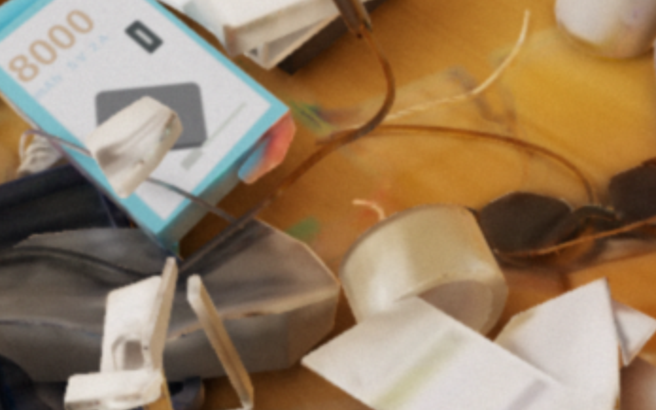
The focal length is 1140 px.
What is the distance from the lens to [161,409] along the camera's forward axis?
1.677ft

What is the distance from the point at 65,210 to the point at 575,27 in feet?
1.116

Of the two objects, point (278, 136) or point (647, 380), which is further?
point (278, 136)

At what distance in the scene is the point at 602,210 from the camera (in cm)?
64.5

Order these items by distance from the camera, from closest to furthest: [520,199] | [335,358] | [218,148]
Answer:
[335,358] → [218,148] → [520,199]

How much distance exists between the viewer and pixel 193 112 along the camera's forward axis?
24.91 inches

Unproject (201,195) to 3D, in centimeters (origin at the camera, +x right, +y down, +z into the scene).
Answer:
(-6.8, -0.5, 61.2)

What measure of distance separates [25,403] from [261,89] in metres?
0.209

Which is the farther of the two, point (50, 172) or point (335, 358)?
point (50, 172)

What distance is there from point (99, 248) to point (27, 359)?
0.082 metres

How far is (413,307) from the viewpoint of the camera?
0.540m

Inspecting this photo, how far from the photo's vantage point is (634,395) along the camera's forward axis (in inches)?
21.00

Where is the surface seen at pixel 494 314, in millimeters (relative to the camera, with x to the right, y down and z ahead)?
(86, 57, 589)

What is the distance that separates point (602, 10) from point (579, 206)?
13.8 centimetres

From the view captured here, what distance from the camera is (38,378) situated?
22.78 inches

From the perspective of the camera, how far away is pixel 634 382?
538 millimetres

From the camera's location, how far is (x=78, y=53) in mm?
659
